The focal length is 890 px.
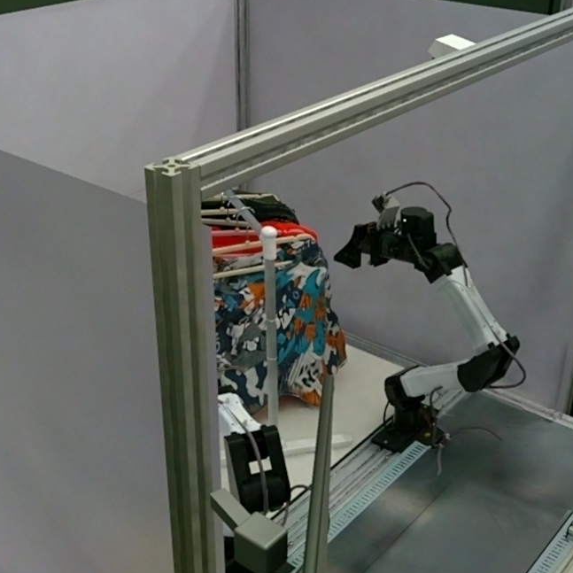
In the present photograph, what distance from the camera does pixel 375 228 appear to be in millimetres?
1946

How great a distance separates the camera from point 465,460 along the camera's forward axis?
6.664 feet

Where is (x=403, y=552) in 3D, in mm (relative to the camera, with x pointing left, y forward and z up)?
(-234, 1779, -533)

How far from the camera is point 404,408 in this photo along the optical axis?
2.074 metres

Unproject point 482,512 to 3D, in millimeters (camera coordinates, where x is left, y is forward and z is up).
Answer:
(-414, 1883, -478)

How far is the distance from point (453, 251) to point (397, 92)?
0.778 meters

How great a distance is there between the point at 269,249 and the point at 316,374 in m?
0.468

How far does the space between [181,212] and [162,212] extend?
0.027 meters

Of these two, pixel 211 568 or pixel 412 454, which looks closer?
pixel 211 568

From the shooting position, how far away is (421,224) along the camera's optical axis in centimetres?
186.7

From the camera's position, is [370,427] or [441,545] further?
[370,427]

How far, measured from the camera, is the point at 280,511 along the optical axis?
74.24 inches

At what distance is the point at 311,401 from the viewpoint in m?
2.193

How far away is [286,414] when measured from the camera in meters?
2.194

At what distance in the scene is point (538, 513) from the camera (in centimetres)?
188.2

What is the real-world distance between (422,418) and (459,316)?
15.66 inches

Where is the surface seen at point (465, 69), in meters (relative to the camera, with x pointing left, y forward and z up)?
(-0.253, 1.261, 0.307)

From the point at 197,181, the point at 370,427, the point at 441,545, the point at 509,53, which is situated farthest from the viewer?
the point at 370,427

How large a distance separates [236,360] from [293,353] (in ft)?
0.441

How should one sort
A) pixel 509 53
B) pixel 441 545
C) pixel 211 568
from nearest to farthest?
pixel 211 568 < pixel 509 53 < pixel 441 545

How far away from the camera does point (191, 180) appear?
879 millimetres

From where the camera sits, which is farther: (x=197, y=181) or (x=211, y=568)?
(x=211, y=568)

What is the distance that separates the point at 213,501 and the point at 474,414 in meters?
1.279
